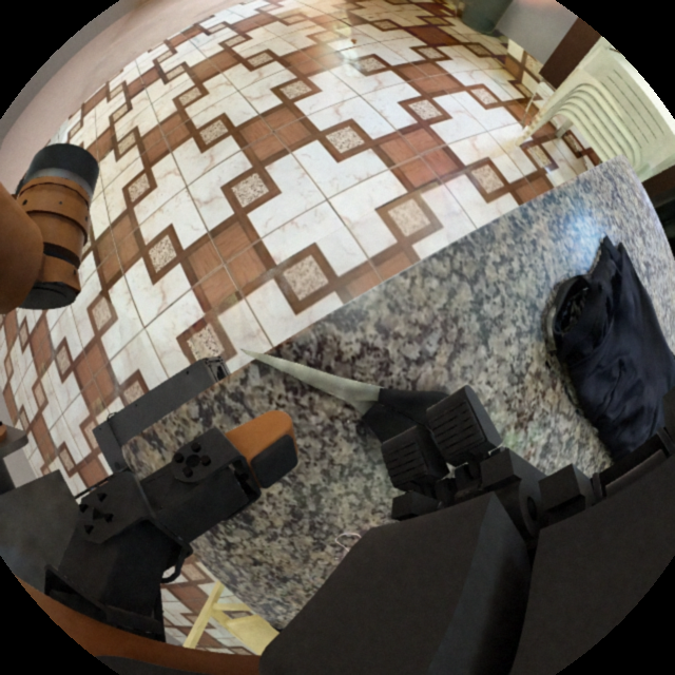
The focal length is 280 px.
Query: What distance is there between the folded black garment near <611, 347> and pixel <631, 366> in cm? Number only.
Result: 6.3
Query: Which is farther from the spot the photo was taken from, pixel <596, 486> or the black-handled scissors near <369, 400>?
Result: black-handled scissors near <369, 400>
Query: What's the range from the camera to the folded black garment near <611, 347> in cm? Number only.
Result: 18.9
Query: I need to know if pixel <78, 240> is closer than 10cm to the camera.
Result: no
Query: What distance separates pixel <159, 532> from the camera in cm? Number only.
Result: 7.5
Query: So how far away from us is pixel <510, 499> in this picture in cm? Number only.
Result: 2.7
